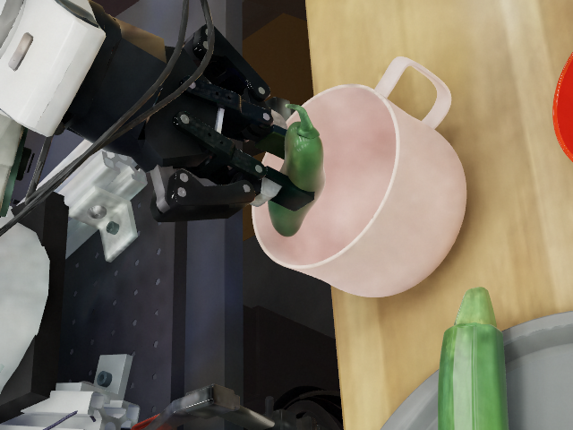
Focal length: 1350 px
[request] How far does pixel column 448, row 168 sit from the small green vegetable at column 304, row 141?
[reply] ~0.107 meters.
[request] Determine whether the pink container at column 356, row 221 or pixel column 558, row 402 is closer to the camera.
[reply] Pixel column 558, row 402.
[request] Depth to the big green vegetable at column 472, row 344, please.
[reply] ~0.791 meters.
